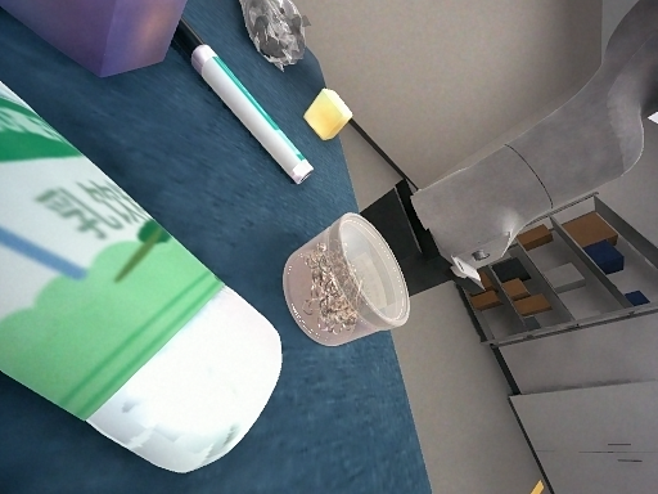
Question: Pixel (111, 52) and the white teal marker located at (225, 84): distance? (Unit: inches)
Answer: 2.4 inches.

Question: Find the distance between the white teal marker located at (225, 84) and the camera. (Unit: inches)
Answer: 5.8 inches.

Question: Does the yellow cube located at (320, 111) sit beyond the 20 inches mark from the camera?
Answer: No.

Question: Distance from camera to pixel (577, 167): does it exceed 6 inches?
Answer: Yes.

